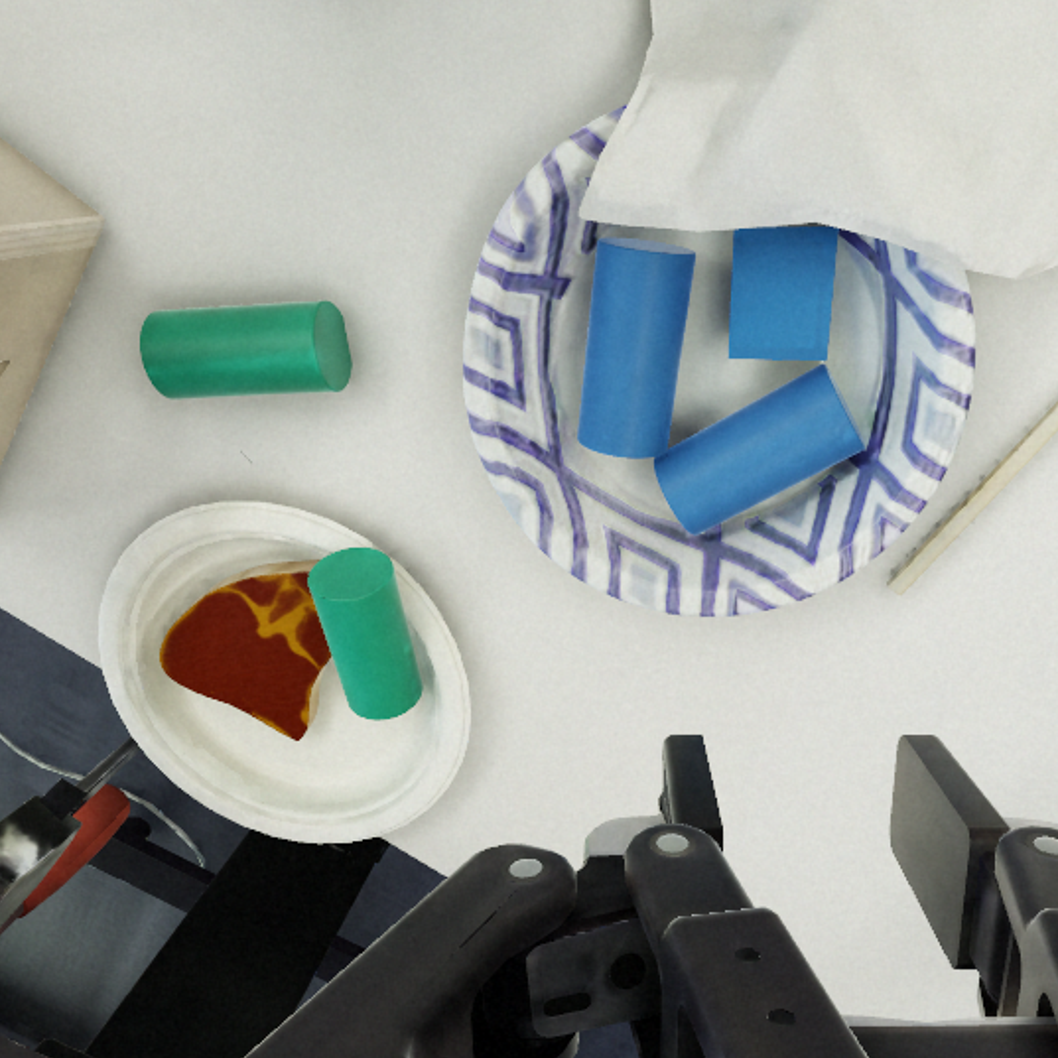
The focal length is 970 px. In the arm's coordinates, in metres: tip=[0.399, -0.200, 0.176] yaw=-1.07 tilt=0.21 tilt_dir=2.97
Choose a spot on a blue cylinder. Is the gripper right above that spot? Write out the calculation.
Blue cylinder: at (639, 347)
Where the gripper would land: (784, 489)
Error right in the picture ≈ -0.045 m
Error up in the picture ≈ 0.046 m
Picture right, in the arm's axes = (cos(yaw), sin(yaw)) = (cos(-1.07), sin(-1.07)) = (0.480, -0.877)
Picture up, in the arm's axes = (-sin(yaw), cos(yaw)) = (0.877, 0.480)
Move = error right · picture right + error up · picture up = -0.045 · (0.480, -0.877) + 0.046 · (0.877, 0.480) = (0.019, 0.062) m
Goal = tip + move = (0.399, -0.200) + (0.019, 0.062) = (0.418, -0.138) m
Length of the move = √(0.019² + 0.062²) = 0.065 m
Lined up (within 0.02 m)? 0.065 ≥ 0.02, so no
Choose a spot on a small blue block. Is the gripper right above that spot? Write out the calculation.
Small blue block: at (796, 282)
Where the gripper would land: (784, 489)
Error right in the picture ≈ -0.001 m
Error up in the picture ≈ 0.063 m
Picture right, in the arm's axes = (cos(yaw), sin(yaw)) = (cos(-1.07), sin(-1.07)) = (0.480, -0.877)
Picture up, in the arm's axes = (-sin(yaw), cos(yaw)) = (0.877, 0.480)
Move = error right · picture right + error up · picture up = -0.001 · (0.480, -0.877) + 0.063 · (0.877, 0.480) = (0.055, 0.031) m
Goal = tip + move = (0.399, -0.200) + (0.055, 0.031) = (0.454, -0.169) m
Length of the move = √(0.055² + 0.031²) = 0.063 m
Lined up (within 0.02 m)? 0.063 ≥ 0.02, so no
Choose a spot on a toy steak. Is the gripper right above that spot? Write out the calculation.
Toy steak: at (274, 629)
Where the gripper would land: (784, 489)
Error right in the picture ≈ -0.187 m
Error up in the picture ≈ -0.063 m
Picture right, in the arm's axes = (cos(yaw), sin(yaw)) = (cos(-1.07), sin(-1.07)) = (0.480, -0.877)
Picture up, in the arm's axes = (-sin(yaw), cos(yaw)) = (0.877, 0.480)
Move = error right · picture right + error up · picture up = -0.187 · (0.480, -0.877) + (-0.063) · (0.877, 0.480) = (-0.145, 0.134) m
Goal = tip + move = (0.399, -0.200) + (-0.145, 0.134) = (0.254, -0.066) m
Length of the move = √((-0.145)² + 0.134²) = 0.197 m
Lined up (within 0.02 m)? 0.197 ≥ 0.02, so no
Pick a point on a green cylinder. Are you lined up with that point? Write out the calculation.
Green cylinder: at (207, 363)
Where the gripper would land: (784, 489)
Error right in the picture ≈ -0.187 m
Error up in the picture ≈ 0.038 m
Picture right, in the arm's axes = (cos(yaw), sin(yaw)) = (cos(-1.07), sin(-1.07)) = (0.480, -0.877)
Picture up, in the arm's axes = (-sin(yaw), cos(yaw)) = (0.877, 0.480)
Move = error right · picture right + error up · picture up = -0.187 · (0.480, -0.877) + 0.038 · (0.877, 0.480) = (-0.056, 0.182) m
Goal = tip + move = (0.399, -0.200) + (-0.056, 0.182) = (0.343, -0.018) m
Length of the move = √((-0.056)² + 0.182²) = 0.190 m
Lined up (within 0.02 m)? 0.190 ≥ 0.02, so no
